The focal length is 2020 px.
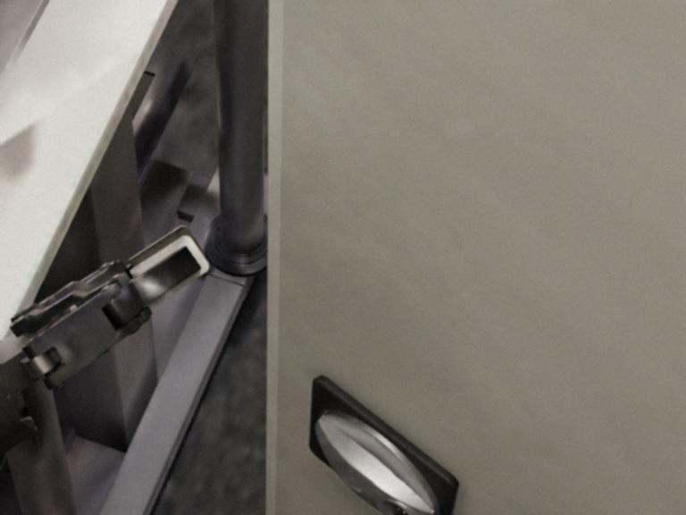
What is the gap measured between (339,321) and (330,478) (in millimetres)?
176

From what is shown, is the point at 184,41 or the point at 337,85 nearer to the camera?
the point at 337,85

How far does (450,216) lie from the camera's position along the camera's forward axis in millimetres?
754

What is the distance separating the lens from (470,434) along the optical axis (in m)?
0.884

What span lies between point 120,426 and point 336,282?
1108mm

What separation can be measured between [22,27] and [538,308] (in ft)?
2.303

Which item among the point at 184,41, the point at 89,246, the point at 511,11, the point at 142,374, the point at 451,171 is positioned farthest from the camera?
the point at 184,41

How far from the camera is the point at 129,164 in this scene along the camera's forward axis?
1.644 metres

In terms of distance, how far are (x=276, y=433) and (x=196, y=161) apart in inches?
47.04

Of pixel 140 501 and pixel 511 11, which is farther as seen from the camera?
pixel 140 501

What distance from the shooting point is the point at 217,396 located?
6.856 feet

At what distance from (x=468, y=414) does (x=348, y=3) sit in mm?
240

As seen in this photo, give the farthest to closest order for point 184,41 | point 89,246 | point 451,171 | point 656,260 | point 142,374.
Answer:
point 184,41
point 142,374
point 89,246
point 451,171
point 656,260

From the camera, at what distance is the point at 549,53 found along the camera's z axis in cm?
63.1

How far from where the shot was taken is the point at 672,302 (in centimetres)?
68.7

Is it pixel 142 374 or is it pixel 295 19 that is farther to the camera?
pixel 142 374

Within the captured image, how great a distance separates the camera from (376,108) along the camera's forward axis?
73.4 centimetres

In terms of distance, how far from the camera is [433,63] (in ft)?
2.243

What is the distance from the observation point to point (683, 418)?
2.427 feet

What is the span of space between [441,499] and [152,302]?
0.195m

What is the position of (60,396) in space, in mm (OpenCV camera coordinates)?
(-281, 138, 2007)

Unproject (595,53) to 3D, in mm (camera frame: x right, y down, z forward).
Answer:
(77, -62, 614)

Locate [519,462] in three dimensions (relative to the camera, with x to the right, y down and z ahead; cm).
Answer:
(7.6, 8.8, 86.9)
